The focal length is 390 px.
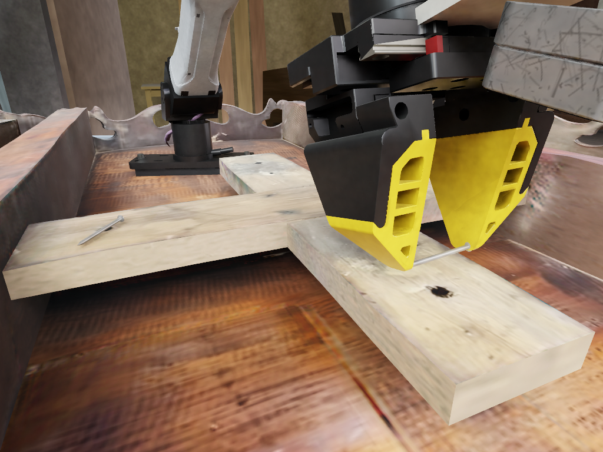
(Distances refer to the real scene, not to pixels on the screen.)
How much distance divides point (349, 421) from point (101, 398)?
0.432 ft

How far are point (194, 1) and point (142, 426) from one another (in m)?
0.402

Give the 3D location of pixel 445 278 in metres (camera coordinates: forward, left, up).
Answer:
(0.203, -0.075, -0.027)

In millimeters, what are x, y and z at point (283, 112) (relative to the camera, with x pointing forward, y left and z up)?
(922, 43, 271)

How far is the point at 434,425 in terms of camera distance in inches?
7.44

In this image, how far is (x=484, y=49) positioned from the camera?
0.477ft

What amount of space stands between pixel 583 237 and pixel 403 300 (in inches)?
9.43

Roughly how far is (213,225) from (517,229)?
300 millimetres

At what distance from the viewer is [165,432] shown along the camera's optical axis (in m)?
0.187

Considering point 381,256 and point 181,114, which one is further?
point 181,114

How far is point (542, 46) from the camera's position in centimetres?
9.8

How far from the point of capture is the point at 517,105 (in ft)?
0.530

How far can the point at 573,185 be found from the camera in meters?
0.331

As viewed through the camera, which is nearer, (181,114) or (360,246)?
(360,246)

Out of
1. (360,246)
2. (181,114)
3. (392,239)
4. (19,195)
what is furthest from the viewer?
(181,114)

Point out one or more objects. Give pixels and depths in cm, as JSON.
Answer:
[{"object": "silver nail", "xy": [434, 257], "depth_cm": 18.3}, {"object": "wooden cross brace", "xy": [512, 345], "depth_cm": 15.4}]

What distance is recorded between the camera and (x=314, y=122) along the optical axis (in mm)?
180

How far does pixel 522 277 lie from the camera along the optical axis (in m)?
0.323
